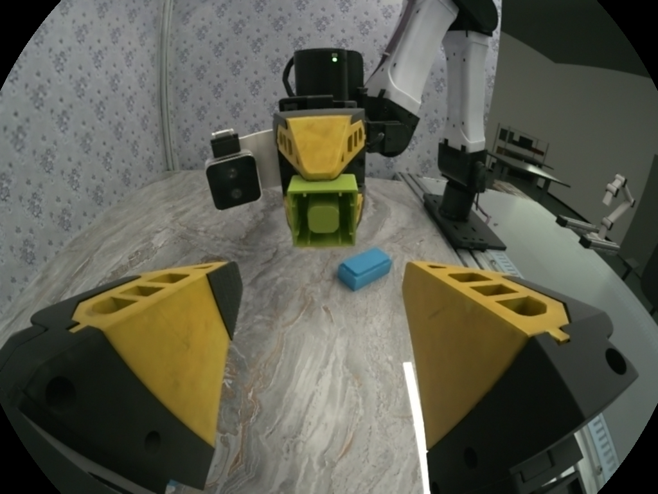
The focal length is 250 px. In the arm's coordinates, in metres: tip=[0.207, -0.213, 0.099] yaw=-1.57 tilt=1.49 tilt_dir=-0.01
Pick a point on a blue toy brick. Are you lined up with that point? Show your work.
Blue toy brick: pixel (356, 275)
Where the gripper would land if it went straight down: (311, 404)
Offset right in the picture ~ 0.044 m
Offset up in the picture ~ 0.139 m
Picture right, in the arm's axes = (cos(yaw), sin(yaw)) = (cos(-1.57), sin(-1.57)) = (0.001, -1.000)
Picture up, in the arm's axes = (-sin(yaw), cos(yaw)) = (1.000, 0.001)
Move = offset right * picture right + offset up * picture up = 0.044 * (0.001, -1.000) + 0.139 * (1.000, 0.001) = (0.139, -0.044) m
Target = tip + move = (0.207, -0.213) + (0.139, -0.044) = (0.346, -0.257) m
Distance to move = sqrt(0.139**2 + (-0.044)**2) = 0.146 m
Lined up (within 0.02 m)? 0.146 >= 0.02, so no
